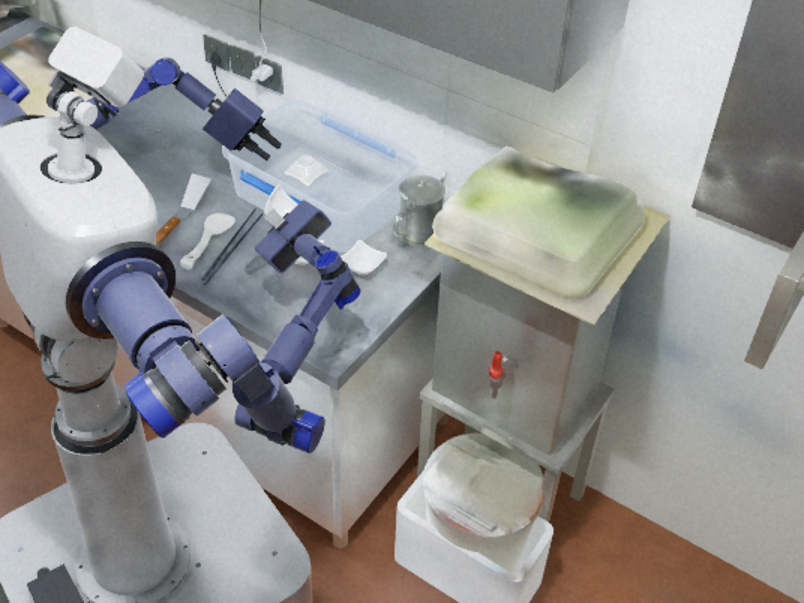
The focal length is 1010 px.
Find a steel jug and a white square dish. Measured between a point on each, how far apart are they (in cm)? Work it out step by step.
Steel jug: at (417, 207), depth ≈ 228.8 cm
White square dish: at (359, 263), depth ≈ 230.7 cm
Offset in the image plane ≈ 18.4 cm
Depth offset = 230.7 - 228.8 = 1.9 cm
Distance = √(offset in the image plane² + depth offset²) = √(18.4² + 1.9²) = 18.5 cm
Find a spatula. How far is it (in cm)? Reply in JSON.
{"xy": [192, 189], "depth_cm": 245.9}
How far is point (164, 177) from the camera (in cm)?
253.5
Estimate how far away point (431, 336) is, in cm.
247.9
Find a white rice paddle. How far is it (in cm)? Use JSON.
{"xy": [221, 222], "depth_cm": 239.7}
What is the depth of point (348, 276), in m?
1.934
